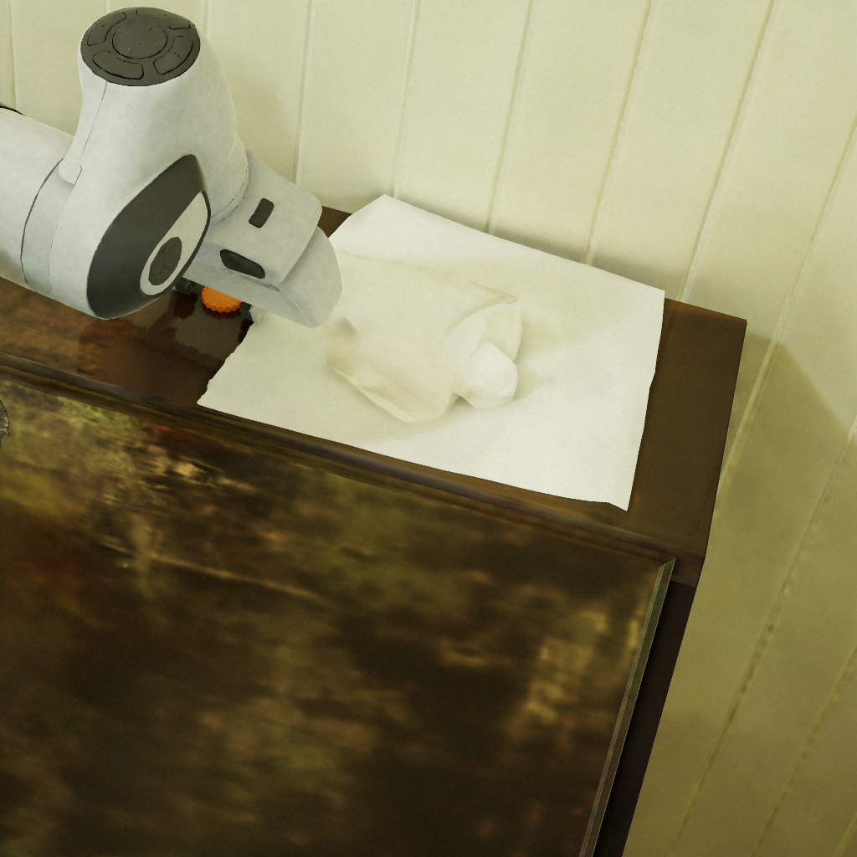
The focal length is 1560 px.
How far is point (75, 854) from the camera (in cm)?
107.3
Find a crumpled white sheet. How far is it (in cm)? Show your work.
Position in the image: (462, 327)
Edge pixels: (327, 325), (516, 369)
Span in pixels = √((516 - 327)² + (369 - 325)²) = 194 px
Real span ≈ 14.9 cm
Distance from the camera = focal length × real span / span in pixels = 1560 × 14.9 / 194 = 119.8 cm
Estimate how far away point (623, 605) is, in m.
1.05
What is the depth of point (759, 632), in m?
1.51
